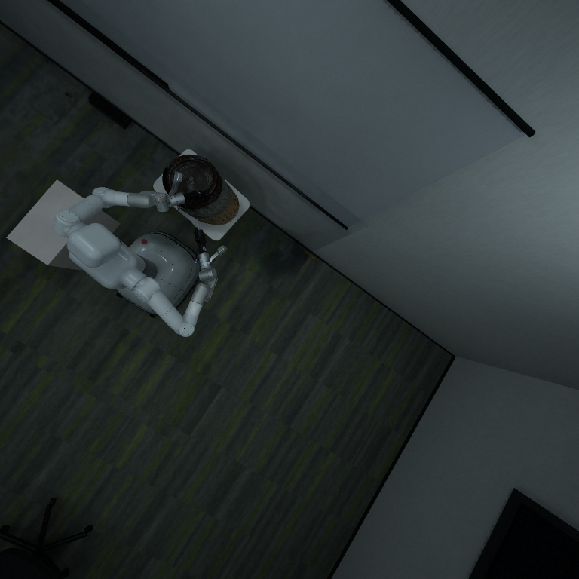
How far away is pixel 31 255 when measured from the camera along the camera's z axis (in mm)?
2434

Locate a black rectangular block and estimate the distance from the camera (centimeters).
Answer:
(105, 106), 252.3 centimeters

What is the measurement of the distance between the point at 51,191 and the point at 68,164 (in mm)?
638

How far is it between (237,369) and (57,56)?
9.372 ft

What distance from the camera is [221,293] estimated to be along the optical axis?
2746 millimetres

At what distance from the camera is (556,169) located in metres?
0.850

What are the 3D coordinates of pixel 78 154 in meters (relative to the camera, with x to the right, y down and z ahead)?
(-1.740, -1.111, 2.512)

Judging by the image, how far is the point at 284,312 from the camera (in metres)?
2.869

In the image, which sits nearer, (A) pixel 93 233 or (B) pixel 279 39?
(B) pixel 279 39

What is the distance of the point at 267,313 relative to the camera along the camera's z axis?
283.4cm

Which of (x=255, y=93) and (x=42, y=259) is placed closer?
(x=255, y=93)

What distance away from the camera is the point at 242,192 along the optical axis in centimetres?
260.3

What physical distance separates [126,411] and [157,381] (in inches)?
13.25

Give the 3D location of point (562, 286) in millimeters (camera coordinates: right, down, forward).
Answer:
(1132, -14, 1264)

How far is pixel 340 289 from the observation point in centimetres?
298.9

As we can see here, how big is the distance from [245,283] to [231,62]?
1786 mm

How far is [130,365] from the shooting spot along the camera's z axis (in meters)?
2.582

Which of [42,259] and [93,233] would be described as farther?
[42,259]
